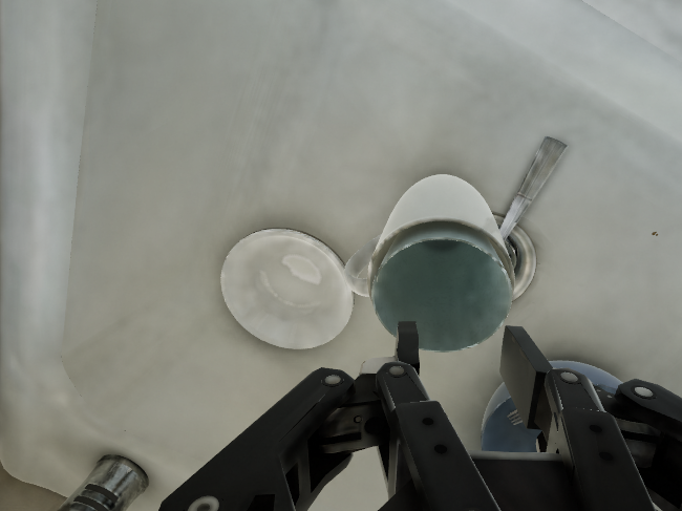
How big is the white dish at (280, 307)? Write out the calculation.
Actual size ≈ 13.6 cm
Edges: (226, 257), (349, 318)
Size in pixels = √((349 - 226)² + (318 - 257)²) = 137 px
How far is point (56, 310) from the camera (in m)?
0.28
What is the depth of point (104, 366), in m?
0.35
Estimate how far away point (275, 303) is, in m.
0.46
